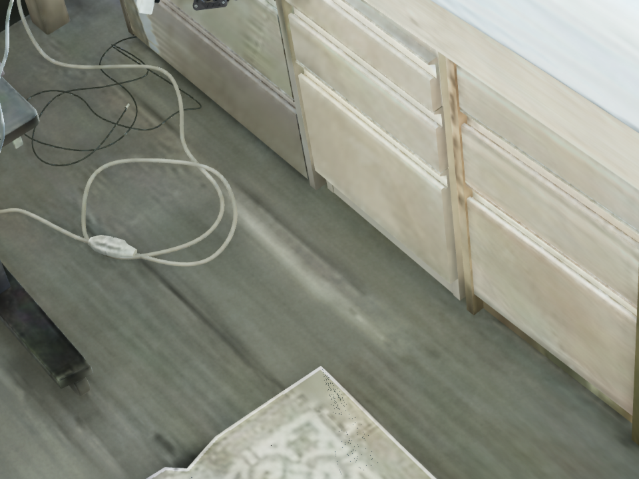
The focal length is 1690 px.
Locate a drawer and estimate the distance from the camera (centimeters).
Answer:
(258,96), 327.9 centimeters

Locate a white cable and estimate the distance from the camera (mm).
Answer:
[101,247], 3254 mm

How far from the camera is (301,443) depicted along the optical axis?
2932 millimetres

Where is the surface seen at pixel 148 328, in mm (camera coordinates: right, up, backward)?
(-318, -166, -3143)

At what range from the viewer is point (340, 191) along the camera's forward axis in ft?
10.564

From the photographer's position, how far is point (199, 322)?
3.138 m

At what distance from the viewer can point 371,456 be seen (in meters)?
2.901

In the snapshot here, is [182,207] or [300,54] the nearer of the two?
[300,54]

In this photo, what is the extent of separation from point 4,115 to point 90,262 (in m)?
0.767

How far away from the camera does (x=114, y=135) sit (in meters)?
3.477

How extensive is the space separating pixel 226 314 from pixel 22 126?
751 mm

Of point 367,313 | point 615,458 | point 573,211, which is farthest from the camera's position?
point 367,313

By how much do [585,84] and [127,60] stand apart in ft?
5.550

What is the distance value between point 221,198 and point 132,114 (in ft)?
1.073

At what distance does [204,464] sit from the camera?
2.926 meters

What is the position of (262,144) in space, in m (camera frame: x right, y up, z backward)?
(-0.115, 0.192, -3.416)

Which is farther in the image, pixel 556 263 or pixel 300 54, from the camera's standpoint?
pixel 300 54

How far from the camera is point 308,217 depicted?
327.8cm

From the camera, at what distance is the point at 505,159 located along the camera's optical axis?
2654 millimetres
